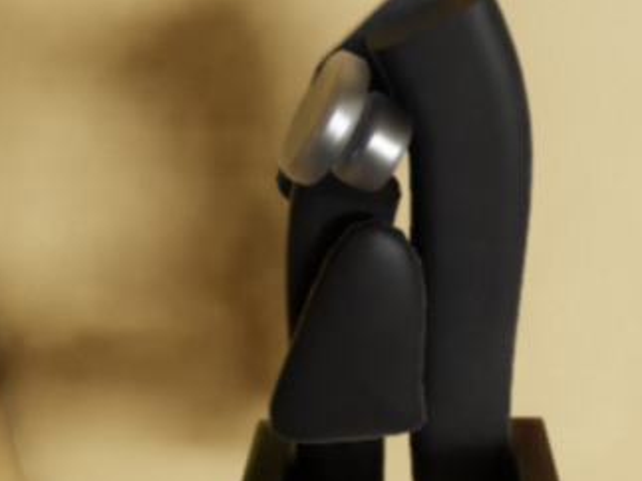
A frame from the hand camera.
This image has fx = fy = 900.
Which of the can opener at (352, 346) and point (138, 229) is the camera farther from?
point (138, 229)

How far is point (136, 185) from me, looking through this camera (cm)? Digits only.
21.7

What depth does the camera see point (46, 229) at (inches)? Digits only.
8.9

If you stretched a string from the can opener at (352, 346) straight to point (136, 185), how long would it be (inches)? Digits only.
3.7

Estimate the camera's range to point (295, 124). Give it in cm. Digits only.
13.4

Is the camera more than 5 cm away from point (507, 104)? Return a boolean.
True

